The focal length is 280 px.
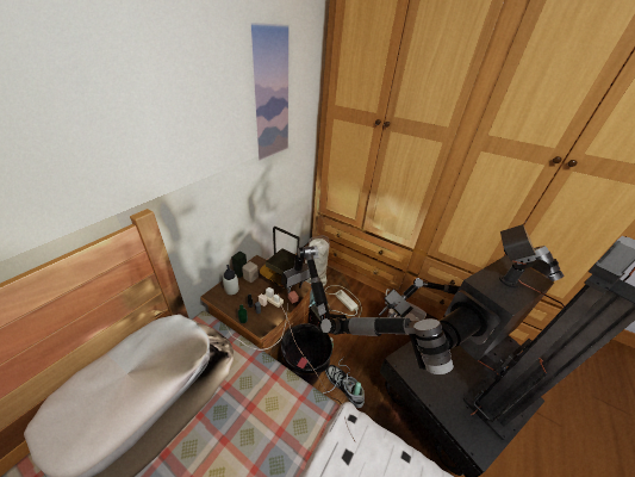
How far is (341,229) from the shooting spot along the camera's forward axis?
86.20 inches

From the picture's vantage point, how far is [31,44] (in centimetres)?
68.8

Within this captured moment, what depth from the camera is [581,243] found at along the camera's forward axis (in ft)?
4.639

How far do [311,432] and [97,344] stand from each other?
93.5 cm

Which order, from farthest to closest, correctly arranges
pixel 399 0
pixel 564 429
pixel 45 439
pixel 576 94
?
pixel 564 429, pixel 399 0, pixel 576 94, pixel 45 439

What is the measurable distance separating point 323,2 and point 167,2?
0.983m

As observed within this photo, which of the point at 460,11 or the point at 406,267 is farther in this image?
the point at 406,267

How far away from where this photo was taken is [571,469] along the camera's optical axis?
1.446 meters

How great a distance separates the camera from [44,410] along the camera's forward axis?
919 mm

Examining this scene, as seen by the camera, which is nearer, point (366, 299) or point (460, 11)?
point (460, 11)

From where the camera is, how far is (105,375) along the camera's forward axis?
3.342 ft

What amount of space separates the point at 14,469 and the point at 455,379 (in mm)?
1785

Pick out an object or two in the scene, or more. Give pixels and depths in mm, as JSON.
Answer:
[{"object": "white bed pillow", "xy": [98, 391], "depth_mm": 980}]

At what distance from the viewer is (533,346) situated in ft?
3.211

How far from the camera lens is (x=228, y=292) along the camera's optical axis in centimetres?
154.6

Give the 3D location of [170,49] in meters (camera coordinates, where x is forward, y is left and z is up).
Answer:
(0.973, 0.524, 0.672)

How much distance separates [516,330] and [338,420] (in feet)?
4.574

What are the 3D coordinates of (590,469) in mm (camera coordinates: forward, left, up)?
(1454, -1369, -1161)
